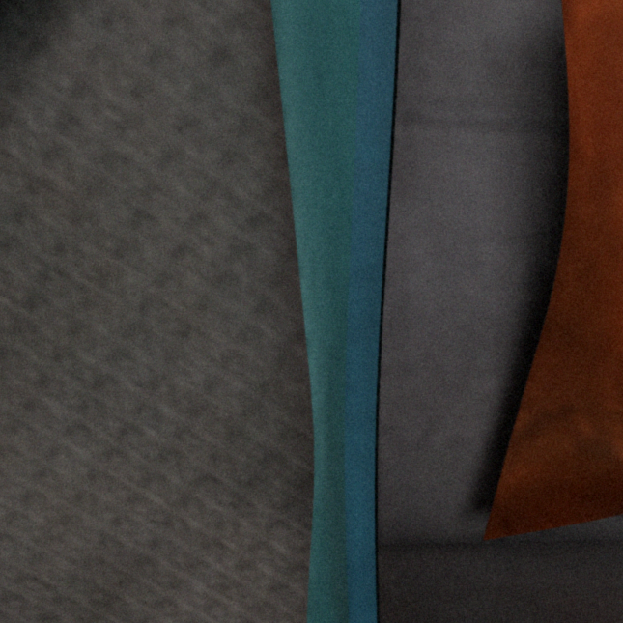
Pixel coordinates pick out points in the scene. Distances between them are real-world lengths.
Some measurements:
Operator: Determine the distance from the point at (x=411, y=240) to the point at (x=18, y=215).
Robot: 8.5 cm
Operator: depth check: the point at (x=11, y=540) vs the point at (x=547, y=434), which is farther
Robot: the point at (x=11, y=540)
Operator: From where this photo was taken, how far away is the point at (x=194, y=294)?
Robot: 20.6 cm
Operator: Find the depth of the point at (x=411, y=240).
Robot: 19.7 cm
